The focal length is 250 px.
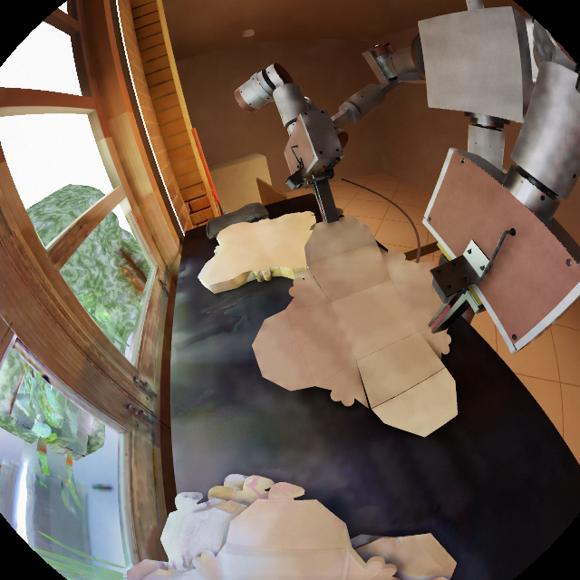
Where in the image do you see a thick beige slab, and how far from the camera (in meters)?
(230, 257), 0.624 meters

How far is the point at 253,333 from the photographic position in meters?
0.464

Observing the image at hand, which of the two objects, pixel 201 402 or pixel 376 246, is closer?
pixel 201 402

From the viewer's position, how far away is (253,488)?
23.7 cm

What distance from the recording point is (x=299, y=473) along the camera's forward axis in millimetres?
262

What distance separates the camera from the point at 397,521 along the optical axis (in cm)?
18.6

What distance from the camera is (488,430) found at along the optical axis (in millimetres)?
236

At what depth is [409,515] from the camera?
0.618 ft

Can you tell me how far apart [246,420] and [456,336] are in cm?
37.2

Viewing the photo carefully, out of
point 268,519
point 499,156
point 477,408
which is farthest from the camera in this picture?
point 499,156

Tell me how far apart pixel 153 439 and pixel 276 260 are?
1.593 ft

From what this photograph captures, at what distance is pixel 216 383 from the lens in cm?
38.9

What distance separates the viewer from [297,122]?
0.327 metres

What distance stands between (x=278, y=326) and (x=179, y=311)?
310mm

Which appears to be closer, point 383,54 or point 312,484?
point 312,484

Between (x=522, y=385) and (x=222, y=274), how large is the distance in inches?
25.40

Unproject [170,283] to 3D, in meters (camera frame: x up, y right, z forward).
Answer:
(0.026, -0.464, 0.906)

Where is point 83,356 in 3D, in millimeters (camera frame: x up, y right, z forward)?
(-110, -340, 307)
